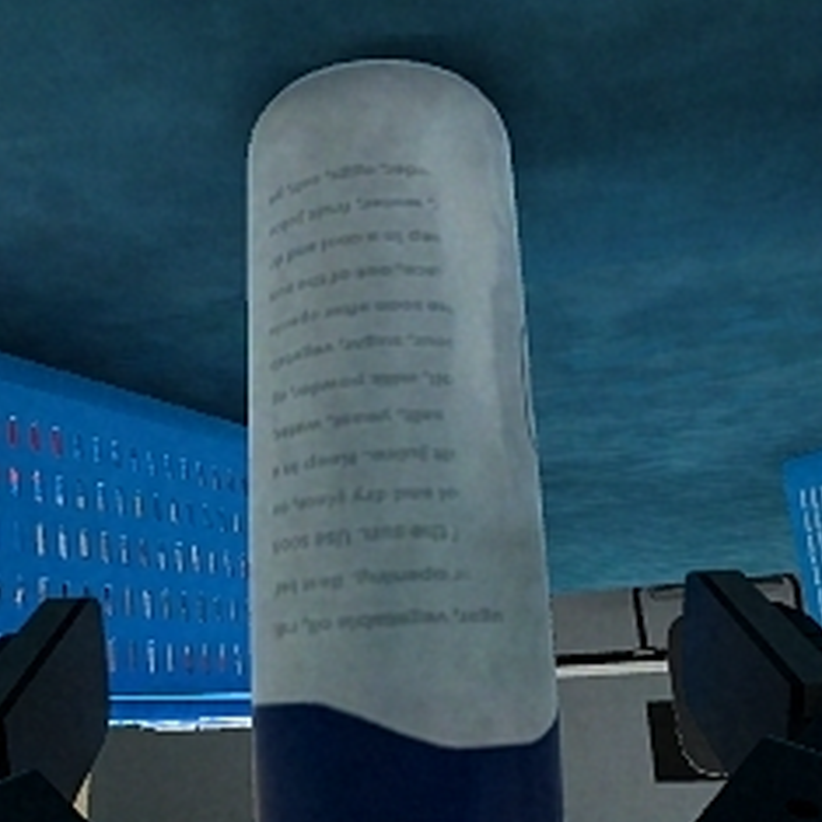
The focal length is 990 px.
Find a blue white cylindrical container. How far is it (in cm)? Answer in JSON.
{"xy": [417, 746], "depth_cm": 13.4}
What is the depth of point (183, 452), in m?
0.341
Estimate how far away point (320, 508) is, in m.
0.147
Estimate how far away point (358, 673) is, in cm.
13.8
